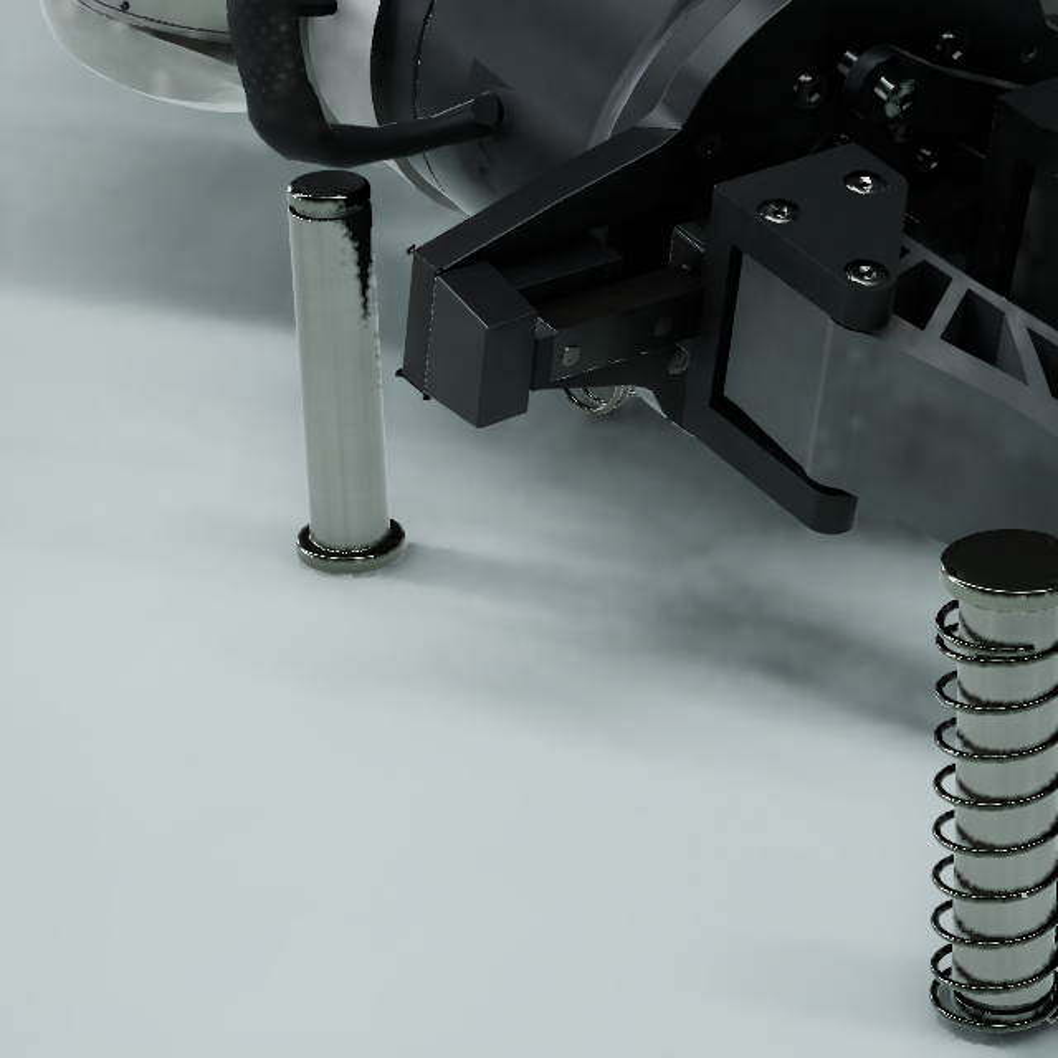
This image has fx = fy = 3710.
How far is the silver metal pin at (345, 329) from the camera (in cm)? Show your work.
Real span ≈ 6.0 cm
Edges: (342, 170), (352, 574)
Apparent span = √((352 - 342)² + (574 - 170)²) = 404 px
Depth = focal length × real span / apparent span = 3710 × 6.0 / 404 = 55.1 cm
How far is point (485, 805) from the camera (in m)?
0.483
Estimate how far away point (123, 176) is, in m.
0.696
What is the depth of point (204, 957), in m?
0.452
